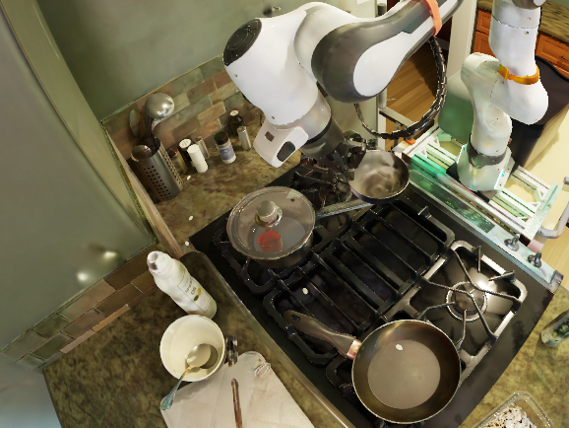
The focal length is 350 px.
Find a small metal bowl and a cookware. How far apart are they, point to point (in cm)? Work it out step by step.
Small metal bowl: at (372, 178), depth ≈ 69.8 cm
Cookware: at (264, 238), depth ≈ 67.9 cm
Gap in the image plane ≈ 24.9 cm
Depth gap = 69.8 − 67.9 = 1.9 cm
Straight-line distance = √(gap in the image plane² + depth gap²) = √(24.9² + 1.9²) = 25.0 cm
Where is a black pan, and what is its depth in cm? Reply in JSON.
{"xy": [412, 372], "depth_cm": 55.3}
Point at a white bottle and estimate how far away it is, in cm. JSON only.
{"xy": [180, 277], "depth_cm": 46.2}
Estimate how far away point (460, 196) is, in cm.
100.3
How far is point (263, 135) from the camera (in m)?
0.515
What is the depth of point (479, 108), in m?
0.810
